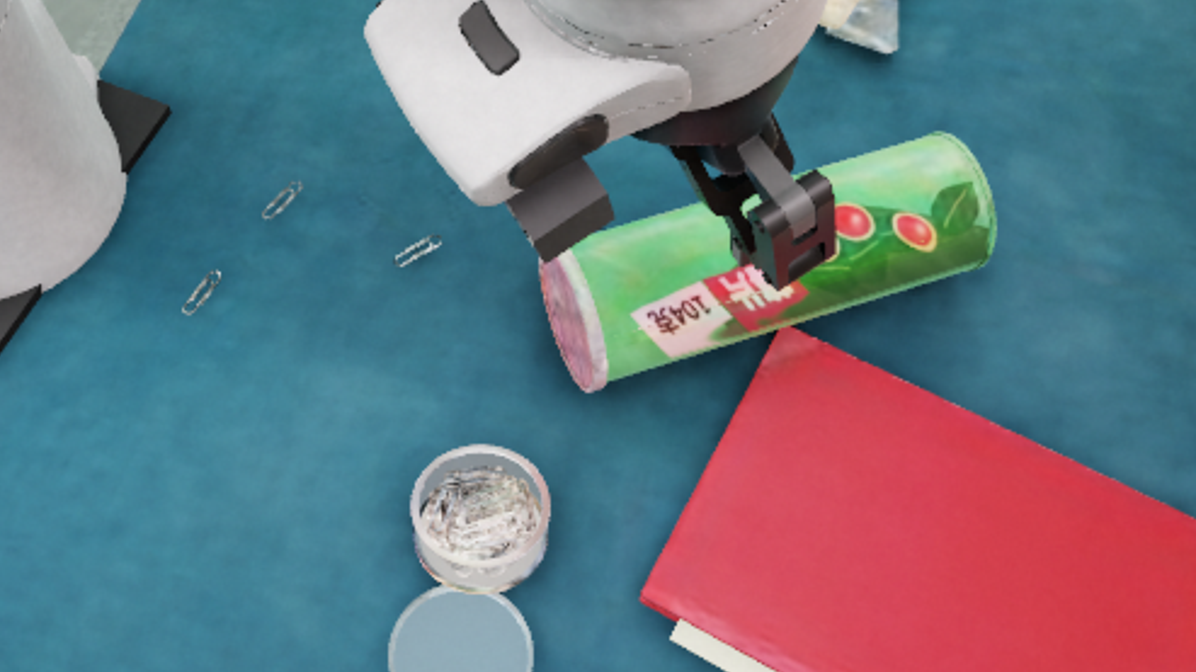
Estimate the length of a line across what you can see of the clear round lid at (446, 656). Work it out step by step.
Physical size ≈ 6.1 cm
Opposite edges: (388, 648), (530, 669)
Apparent size = √((530 − 388)² + (669 − 648)²) = 144 px
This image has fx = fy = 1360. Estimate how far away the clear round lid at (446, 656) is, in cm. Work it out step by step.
Distance from the camera = focal length × physical size / apparent size = 1360 × 6.1 / 144 = 57.6 cm
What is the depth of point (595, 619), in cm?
58.8
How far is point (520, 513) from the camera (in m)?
0.59
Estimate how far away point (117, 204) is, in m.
0.70
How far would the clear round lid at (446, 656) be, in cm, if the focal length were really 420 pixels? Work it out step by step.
Distance from the camera = focal length × physical size / apparent size = 420 × 6.1 / 144 = 17.8 cm
